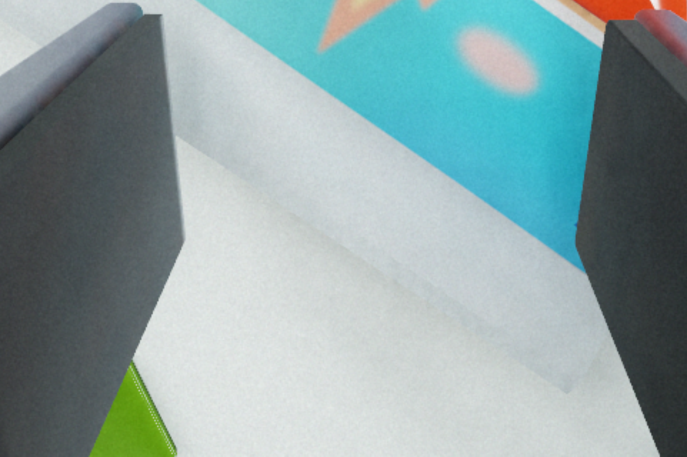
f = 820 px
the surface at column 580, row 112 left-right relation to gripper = Right
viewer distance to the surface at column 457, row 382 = 174 millimetres
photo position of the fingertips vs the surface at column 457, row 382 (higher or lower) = Higher
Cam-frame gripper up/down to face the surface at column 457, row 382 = Down
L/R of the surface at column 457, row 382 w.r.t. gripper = Right
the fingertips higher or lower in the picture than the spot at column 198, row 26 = Lower
